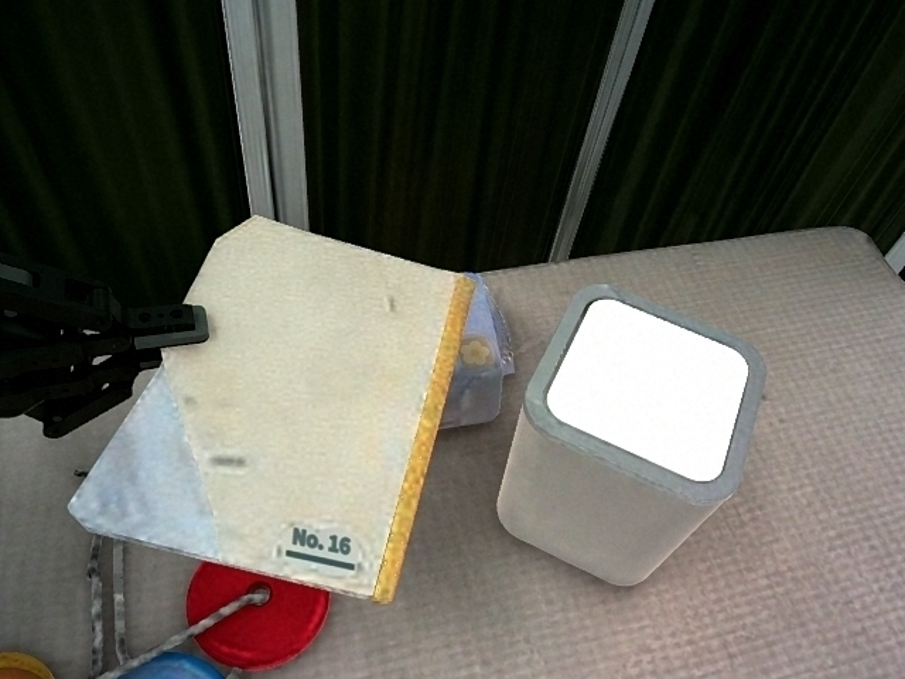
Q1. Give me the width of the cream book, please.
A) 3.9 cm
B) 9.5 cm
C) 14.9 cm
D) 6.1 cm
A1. C)

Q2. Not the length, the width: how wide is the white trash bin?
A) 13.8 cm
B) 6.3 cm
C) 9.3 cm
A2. A)

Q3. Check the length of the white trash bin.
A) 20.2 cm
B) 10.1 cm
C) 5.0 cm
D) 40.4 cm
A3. A)

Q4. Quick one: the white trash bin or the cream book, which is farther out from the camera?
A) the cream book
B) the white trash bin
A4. B)

